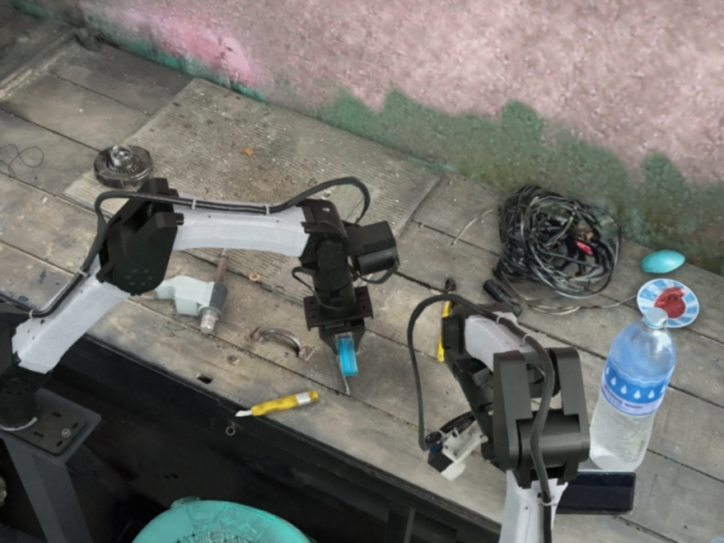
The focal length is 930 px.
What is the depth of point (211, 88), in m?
1.927
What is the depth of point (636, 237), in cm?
175.7
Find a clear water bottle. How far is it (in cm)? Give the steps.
Position in the image: (652, 361)
Edge pixels: (600, 387), (658, 407)
Apparent size = sqrt((658 - 600)^2 + (407 - 387)^2) = 61 px
Physical size ≈ 8.3 cm
Distance from the camera = focal length * physical size / apparent size = 930 * 8.3 / 61 = 126.5 cm
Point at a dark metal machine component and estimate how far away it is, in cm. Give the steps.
Position in the image: (130, 164)
Edge pixels: (93, 166), (154, 166)
Apparent size = 154 - 93 = 61 px
Physical size ≈ 10.9 cm
Distance from the camera = focal length * physical size / apparent size = 930 * 10.9 / 61 = 166.2 cm
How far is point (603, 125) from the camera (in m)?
1.622
